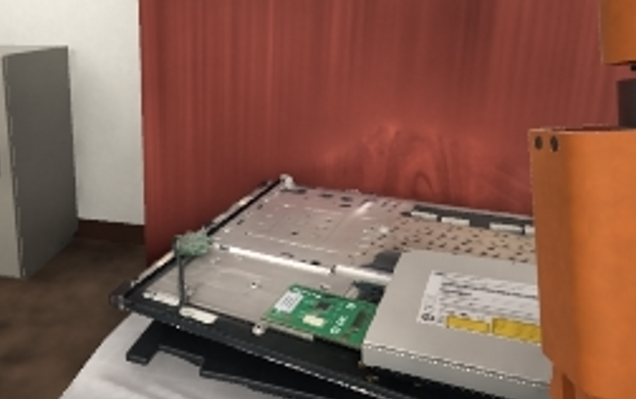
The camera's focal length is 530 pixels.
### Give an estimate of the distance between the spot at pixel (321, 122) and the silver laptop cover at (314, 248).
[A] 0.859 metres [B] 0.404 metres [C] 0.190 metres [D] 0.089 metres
C

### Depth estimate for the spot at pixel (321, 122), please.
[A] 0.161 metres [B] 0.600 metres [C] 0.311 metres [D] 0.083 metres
B

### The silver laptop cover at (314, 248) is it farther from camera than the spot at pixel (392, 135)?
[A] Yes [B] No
B

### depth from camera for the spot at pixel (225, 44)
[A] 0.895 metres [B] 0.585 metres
B

